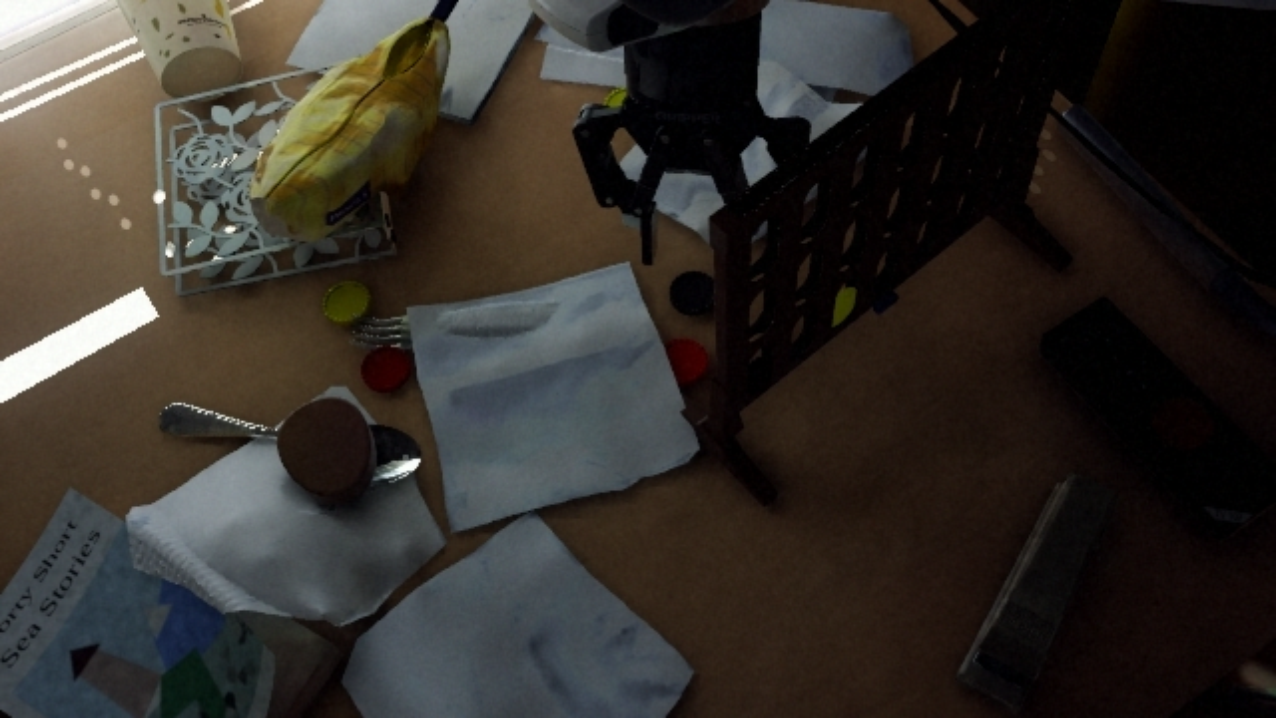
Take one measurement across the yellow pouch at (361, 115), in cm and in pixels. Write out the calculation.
Physical span ~ 8.8 cm
Edges: (313, 85), (422, 154)
Span in the image = sqrt((422 - 313)**2 + (154 - 85)**2) = 129 px
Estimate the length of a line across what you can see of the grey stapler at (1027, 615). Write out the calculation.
Physical span ~ 14.0 cm
Edges: (985, 697), (1097, 482)
Span in the image = sqrt((1097 - 985)**2 + (697 - 482)**2) = 242 px
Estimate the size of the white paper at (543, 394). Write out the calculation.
Physical span ~ 15.9 cm
Edges: (430, 419), (671, 367)
Span in the image = sqrt((671 - 430)**2 + (419 - 367)**2) = 247 px
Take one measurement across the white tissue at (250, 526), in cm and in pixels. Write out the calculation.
Physical span ~ 18.9 cm
Edges: (129, 513), (442, 547)
Span in the image = sqrt((442 - 129)**2 + (547 - 513)**2) = 315 px
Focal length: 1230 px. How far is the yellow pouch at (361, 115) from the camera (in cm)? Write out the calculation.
Distance from the camera = focal length * physical span / span in the image = 1230 * 8.8 / 129 = 83.9 cm
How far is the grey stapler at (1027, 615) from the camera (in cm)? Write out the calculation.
Distance from the camera = focal length * physical span / span in the image = 1230 * 14.0 / 242 = 71.2 cm
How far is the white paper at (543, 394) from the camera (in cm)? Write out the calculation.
Distance from the camera = focal length * physical span / span in the image = 1230 * 15.9 / 247 = 79.2 cm
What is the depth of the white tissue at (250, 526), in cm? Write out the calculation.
Distance from the camera = focal length * physical span / span in the image = 1230 * 18.9 / 315 = 73.8 cm
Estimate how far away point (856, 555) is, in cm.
73.9
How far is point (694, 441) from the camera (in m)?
0.771
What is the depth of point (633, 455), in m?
0.776
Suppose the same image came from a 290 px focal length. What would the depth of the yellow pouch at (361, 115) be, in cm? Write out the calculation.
Distance from the camera = focal length * physical span / span in the image = 290 * 8.8 / 129 = 19.8 cm
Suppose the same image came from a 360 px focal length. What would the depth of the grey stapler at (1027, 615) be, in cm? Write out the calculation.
Distance from the camera = focal length * physical span / span in the image = 360 * 14.0 / 242 = 20.8 cm
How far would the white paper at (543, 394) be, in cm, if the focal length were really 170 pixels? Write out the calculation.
Distance from the camera = focal length * physical span / span in the image = 170 * 15.9 / 247 = 10.9 cm
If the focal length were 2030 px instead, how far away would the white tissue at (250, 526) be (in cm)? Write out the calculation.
Distance from the camera = focal length * physical span / span in the image = 2030 * 18.9 / 315 = 121.8 cm
